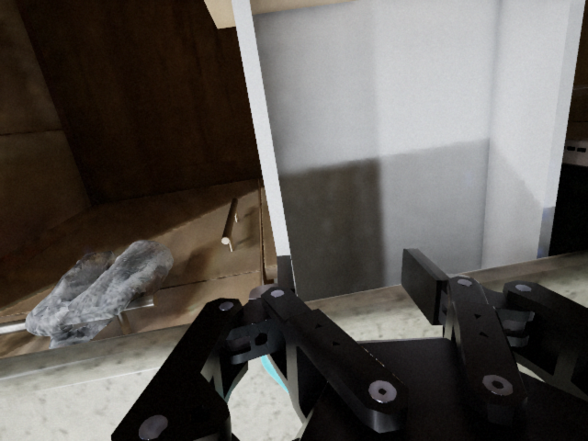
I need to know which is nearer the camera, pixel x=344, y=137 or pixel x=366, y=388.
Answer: pixel x=366, y=388
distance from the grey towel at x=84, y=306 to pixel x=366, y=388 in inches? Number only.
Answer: 12.3
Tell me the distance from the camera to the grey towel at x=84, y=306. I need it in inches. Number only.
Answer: 11.6
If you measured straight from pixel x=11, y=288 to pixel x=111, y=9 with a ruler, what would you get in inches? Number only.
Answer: 30.9
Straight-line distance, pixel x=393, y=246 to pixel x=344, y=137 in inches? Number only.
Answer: 5.6
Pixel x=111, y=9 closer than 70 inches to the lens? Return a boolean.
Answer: true
